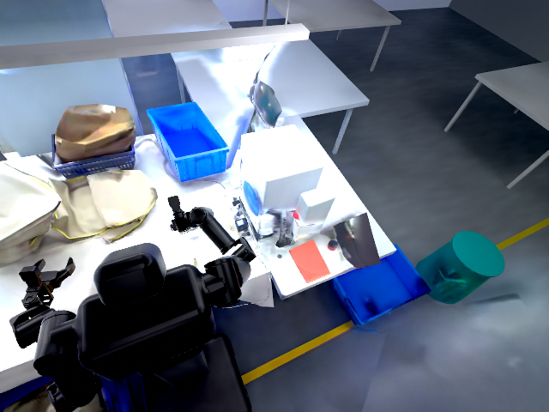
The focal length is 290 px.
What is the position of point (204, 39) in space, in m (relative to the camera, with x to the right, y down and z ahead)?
(-0.265, -0.633, 1.110)

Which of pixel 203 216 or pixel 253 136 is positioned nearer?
pixel 203 216

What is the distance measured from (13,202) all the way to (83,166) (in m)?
0.465

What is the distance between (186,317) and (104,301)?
0.657ft

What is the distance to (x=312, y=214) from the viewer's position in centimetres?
135.3

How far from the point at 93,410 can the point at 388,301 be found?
182.4cm

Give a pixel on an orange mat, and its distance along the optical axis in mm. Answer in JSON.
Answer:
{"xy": [309, 267], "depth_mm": 1470}

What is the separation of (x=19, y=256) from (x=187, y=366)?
93.1 cm

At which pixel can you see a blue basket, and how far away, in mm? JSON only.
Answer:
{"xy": [127, 160], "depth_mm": 1691}

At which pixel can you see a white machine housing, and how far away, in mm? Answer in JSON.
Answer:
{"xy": [265, 174], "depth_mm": 1177}

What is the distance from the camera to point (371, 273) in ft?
7.342

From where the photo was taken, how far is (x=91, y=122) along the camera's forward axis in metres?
1.486

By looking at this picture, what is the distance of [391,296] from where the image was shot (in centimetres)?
214.6

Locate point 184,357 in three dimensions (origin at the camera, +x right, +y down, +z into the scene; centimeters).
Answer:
(-30.7, 51.4, 99.3)

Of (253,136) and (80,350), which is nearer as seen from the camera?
(80,350)

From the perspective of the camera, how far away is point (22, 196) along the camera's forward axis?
1.207 m

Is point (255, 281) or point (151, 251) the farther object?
point (255, 281)

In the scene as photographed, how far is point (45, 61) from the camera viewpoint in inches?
37.42

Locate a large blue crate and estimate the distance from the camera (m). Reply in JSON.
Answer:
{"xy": [190, 157], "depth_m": 1.558}

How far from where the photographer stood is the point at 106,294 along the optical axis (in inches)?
26.82

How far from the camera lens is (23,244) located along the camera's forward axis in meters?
1.296
